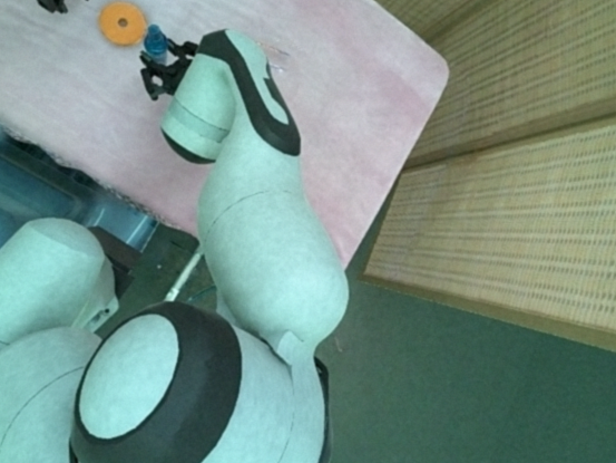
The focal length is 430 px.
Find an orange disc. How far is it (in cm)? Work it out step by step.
Position in the image: (137, 26)
Opposite edges: (123, 2), (123, 45)
Apparent span = 45 − 2 = 43 px
True span ≈ 9.0 cm
Depth = focal length × true span ÷ apparent span = 430 × 9.0 ÷ 43 = 90.0 cm
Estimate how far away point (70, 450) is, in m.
0.264
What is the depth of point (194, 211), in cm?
89.6
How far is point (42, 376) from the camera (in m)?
0.344
